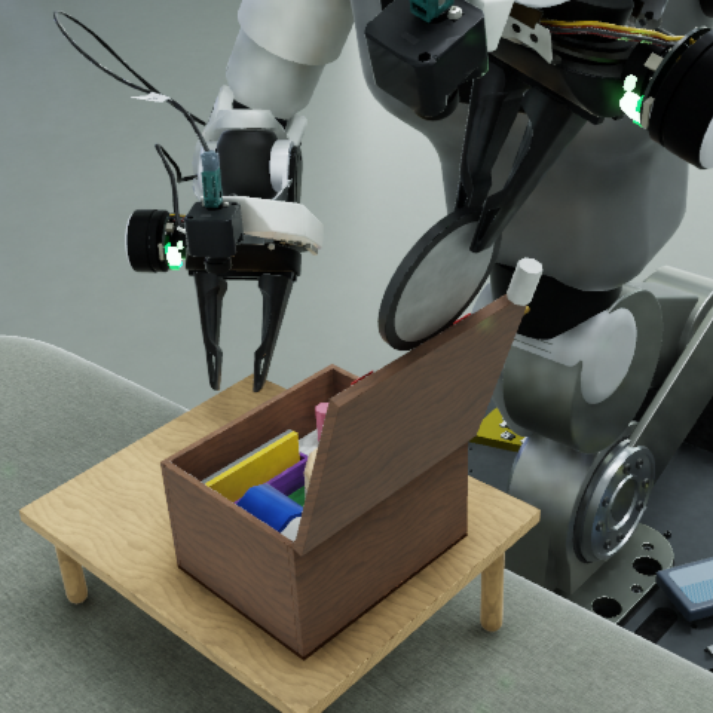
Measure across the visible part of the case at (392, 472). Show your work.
Physical size ≈ 13.2 cm
Edge pixels: (330, 363), (440, 556)
Size in the image = sqrt((440 - 330)^2 + (556 - 363)^2) = 222 px
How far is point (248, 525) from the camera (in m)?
0.558
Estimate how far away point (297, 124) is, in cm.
92.2
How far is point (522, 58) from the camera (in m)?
0.402
